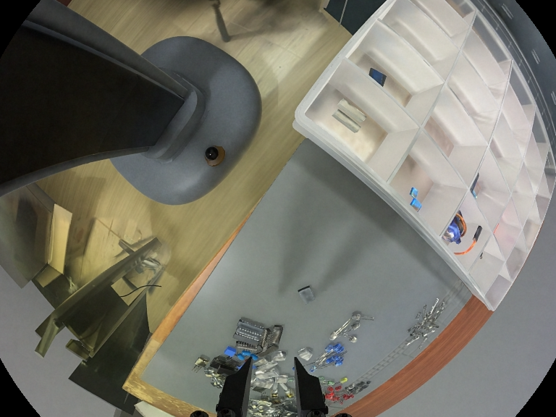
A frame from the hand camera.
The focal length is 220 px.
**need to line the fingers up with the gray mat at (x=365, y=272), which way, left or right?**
right

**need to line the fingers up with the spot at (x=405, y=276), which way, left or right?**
right

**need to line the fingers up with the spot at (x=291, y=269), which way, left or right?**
right

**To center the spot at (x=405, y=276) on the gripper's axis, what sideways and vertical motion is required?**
right by 12.6 cm and up by 4.8 cm

